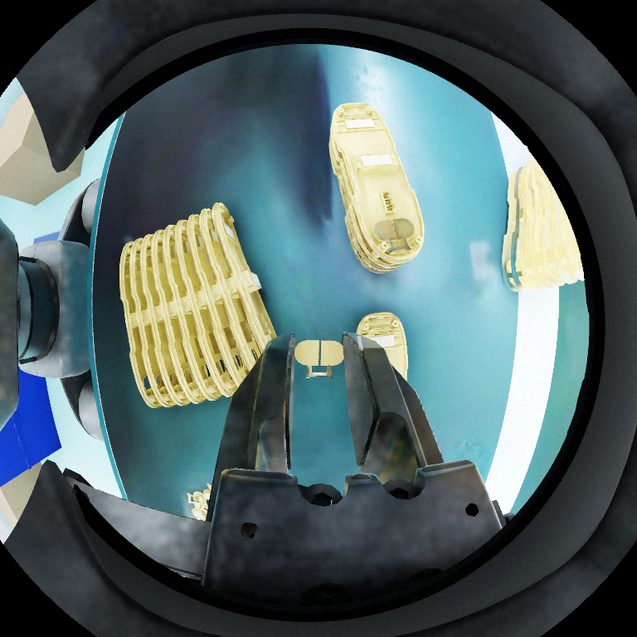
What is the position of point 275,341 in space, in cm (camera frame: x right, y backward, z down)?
(-1.4, -8.9, 0.8)

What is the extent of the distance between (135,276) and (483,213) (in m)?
0.22

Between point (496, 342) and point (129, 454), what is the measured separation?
0.29 metres

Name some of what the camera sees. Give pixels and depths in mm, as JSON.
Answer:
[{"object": "yellow tray", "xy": [371, 182], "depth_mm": 120}]

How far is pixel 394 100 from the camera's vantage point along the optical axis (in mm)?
144

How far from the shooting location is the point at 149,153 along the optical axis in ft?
0.46

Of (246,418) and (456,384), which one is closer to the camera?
(246,418)

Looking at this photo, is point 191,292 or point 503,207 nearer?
point 191,292

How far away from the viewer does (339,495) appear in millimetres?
28

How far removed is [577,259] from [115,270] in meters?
0.28

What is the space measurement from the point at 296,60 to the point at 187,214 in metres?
0.15

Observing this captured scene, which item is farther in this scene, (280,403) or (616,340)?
(280,403)

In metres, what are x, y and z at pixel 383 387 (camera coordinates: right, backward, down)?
(0.016, -0.063, 0.017)

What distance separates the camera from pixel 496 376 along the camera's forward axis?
0.520ft

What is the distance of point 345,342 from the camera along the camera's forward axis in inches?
3.96

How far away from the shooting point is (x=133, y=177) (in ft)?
0.47

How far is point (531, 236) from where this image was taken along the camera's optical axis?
12.2 cm

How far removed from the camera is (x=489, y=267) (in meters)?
0.15
